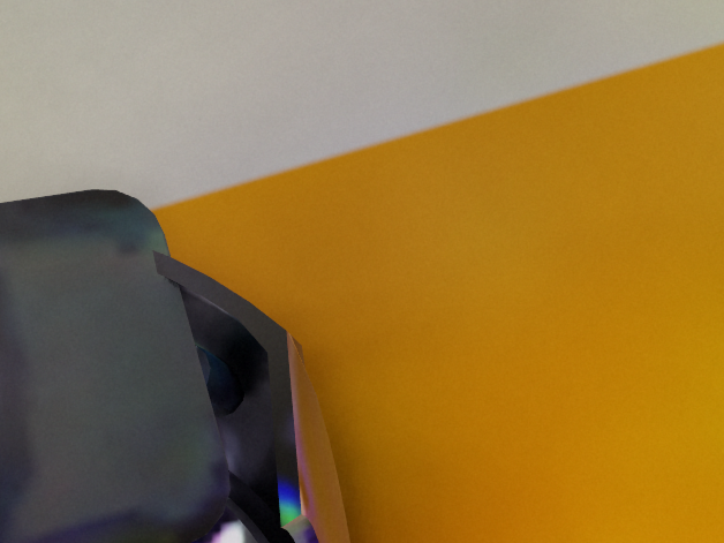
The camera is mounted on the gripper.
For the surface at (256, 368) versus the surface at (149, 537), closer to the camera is the surface at (149, 537).
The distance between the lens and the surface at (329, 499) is 11.3 centimetres.
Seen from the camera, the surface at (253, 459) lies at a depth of 13.1 centimetres.
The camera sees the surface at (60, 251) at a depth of 10.0 centimetres.
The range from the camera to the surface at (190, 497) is 9.7 centimetres.
